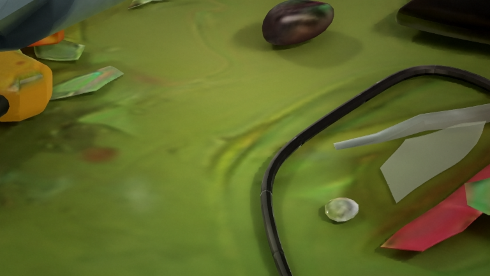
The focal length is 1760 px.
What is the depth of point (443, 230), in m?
0.60
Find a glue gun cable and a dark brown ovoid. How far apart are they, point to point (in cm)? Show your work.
Glue gun cable: pixel (338, 112), depth ≈ 67.6 cm
Dark brown ovoid: pixel (293, 24), depth ≈ 71.7 cm
Gap across the image ≈ 4.0 cm
Depth gap = 71.7 − 67.6 = 4.1 cm
Straight-line distance = √(gap across the image² + depth gap²) = √(4.0² + 4.1²) = 5.7 cm
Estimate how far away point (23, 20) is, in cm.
35.3
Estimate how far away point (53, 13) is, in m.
0.35
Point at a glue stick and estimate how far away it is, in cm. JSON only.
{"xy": [475, 111], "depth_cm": 66.8}
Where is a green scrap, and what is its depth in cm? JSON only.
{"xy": [96, 81], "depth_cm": 71.1}
